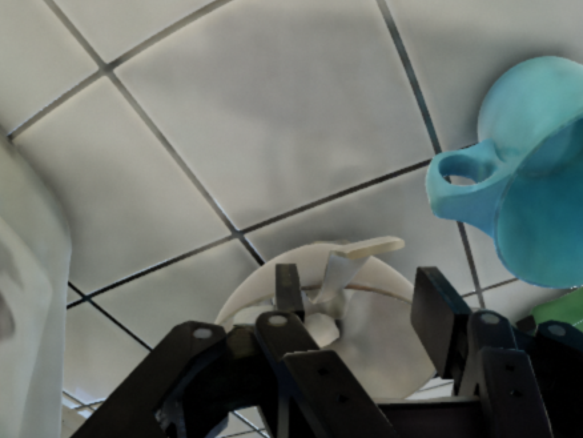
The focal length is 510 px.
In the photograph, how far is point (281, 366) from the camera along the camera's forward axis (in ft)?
0.33

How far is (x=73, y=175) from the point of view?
234 millimetres

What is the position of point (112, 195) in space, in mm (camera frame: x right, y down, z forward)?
(-89, -14, 245)

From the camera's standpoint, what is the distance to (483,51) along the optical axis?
7.92 inches

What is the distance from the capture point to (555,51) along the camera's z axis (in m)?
0.20

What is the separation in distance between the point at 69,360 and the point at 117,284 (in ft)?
0.34

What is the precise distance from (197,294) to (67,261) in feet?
0.28

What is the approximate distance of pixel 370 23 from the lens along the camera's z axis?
19.3cm

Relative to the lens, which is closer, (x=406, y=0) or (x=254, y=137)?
(x=406, y=0)

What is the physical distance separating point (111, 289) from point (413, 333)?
18.2cm

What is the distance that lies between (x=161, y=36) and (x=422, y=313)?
144 millimetres

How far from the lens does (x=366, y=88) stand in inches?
8.42

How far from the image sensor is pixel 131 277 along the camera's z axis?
0.945 feet

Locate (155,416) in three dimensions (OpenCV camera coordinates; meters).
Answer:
(-0.025, 0.036, 0.085)

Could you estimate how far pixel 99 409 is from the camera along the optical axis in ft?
0.28
